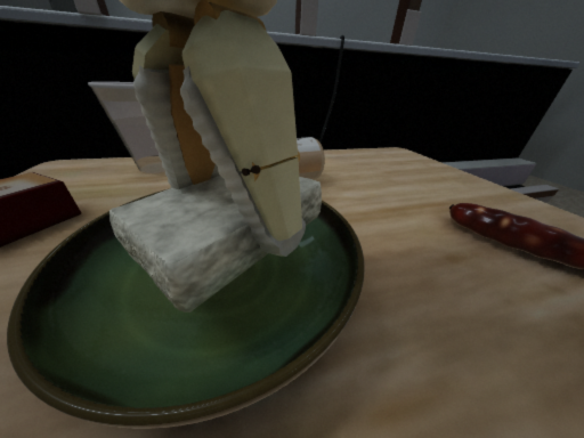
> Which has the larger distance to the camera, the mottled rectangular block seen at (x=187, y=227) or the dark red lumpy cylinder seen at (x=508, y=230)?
dark red lumpy cylinder
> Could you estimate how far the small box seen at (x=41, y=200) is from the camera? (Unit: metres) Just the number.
0.218
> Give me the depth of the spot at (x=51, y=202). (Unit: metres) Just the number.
0.226
